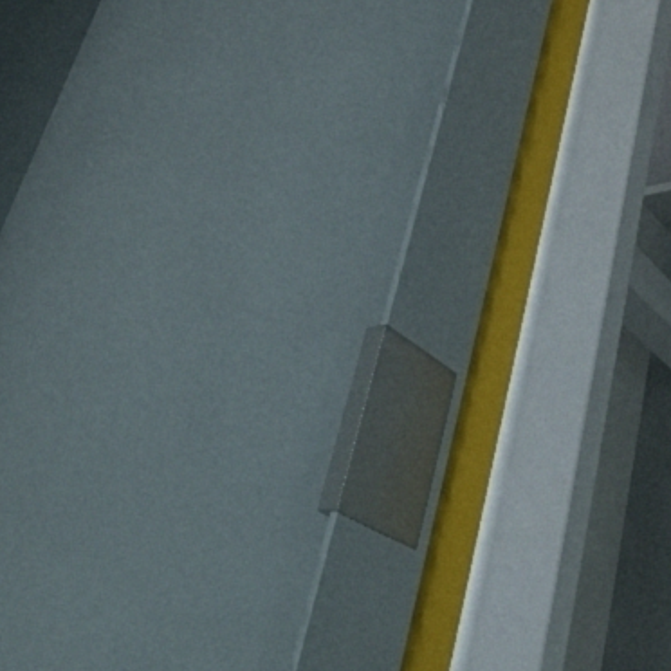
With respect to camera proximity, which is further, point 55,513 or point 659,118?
point 659,118

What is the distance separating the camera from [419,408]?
0.168 meters

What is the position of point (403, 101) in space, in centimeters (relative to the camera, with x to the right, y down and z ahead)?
(1.5, -5.2, 23.0)

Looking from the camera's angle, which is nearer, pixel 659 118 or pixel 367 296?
pixel 367 296

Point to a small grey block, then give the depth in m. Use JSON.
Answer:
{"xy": [381, 487], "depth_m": 0.159}

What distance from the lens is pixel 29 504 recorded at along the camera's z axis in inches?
10.39

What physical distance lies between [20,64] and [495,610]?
295 millimetres

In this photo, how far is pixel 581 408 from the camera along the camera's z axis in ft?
0.617

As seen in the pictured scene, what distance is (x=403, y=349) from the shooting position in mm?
166

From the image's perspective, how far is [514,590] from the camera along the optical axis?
16.8cm

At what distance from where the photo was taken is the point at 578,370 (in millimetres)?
189

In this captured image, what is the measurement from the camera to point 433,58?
22.9 cm

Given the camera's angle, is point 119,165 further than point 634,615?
No

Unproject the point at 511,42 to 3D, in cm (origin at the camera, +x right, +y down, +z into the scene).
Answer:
(3.4, -5.7, 19.9)

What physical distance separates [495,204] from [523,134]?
0.022 metres

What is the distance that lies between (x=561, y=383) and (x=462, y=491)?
0.030 m

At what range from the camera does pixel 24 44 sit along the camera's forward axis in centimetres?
38.4

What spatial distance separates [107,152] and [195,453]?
0.146 meters
